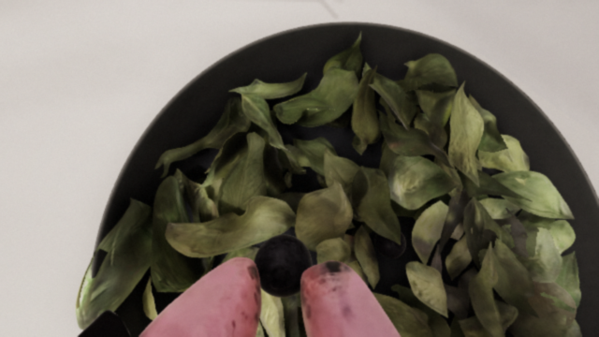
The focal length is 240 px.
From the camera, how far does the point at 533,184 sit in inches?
5.02

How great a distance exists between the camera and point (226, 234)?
0.351 ft

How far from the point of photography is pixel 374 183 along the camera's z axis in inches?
4.56

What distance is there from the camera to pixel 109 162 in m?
0.13

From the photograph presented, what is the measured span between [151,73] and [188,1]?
0.05 m

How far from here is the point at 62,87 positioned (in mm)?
130

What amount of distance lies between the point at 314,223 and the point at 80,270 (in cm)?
11.5

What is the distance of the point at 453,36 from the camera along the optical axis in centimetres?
16.4

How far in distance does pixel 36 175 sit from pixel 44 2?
0.336 ft

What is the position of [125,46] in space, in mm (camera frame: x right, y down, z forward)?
(-101, -71, 139)

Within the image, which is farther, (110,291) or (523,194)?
(523,194)

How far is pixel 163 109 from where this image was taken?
9.7 centimetres

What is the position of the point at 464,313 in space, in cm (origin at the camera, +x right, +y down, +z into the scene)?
(8.7, 7.6, 12.5)

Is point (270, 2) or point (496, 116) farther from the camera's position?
point (270, 2)

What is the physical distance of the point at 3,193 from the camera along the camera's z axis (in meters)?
0.12

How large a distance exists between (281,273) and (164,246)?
0.204ft
